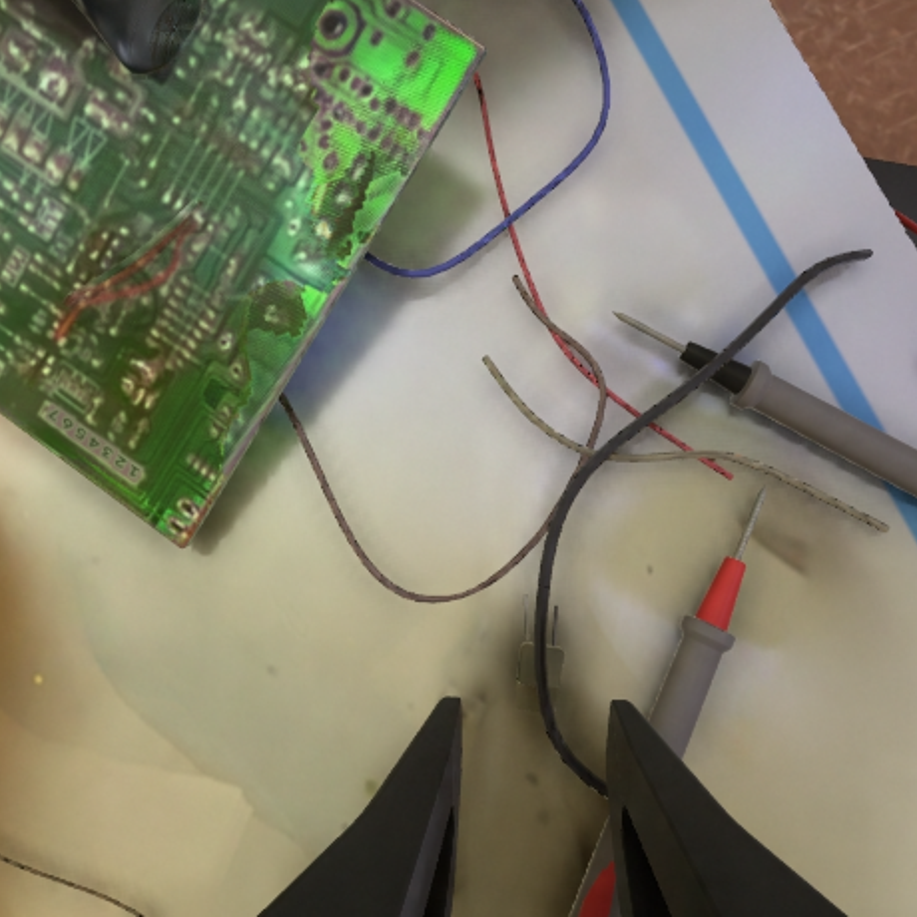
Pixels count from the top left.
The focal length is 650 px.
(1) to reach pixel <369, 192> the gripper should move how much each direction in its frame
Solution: Left by 3.5 centimetres, up by 8.1 centimetres, forward by 7.0 centimetres
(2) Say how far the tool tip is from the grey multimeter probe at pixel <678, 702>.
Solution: Roughly 6.5 centimetres
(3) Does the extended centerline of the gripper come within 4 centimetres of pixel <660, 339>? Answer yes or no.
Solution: No
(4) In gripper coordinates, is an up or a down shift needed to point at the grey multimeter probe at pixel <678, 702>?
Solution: Down
